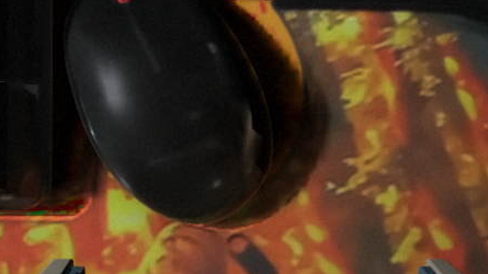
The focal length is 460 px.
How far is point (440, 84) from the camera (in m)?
0.177
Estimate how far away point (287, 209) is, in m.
0.167
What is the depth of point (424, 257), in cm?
16.2
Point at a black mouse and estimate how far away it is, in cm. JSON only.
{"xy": [190, 152], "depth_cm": 14.6}
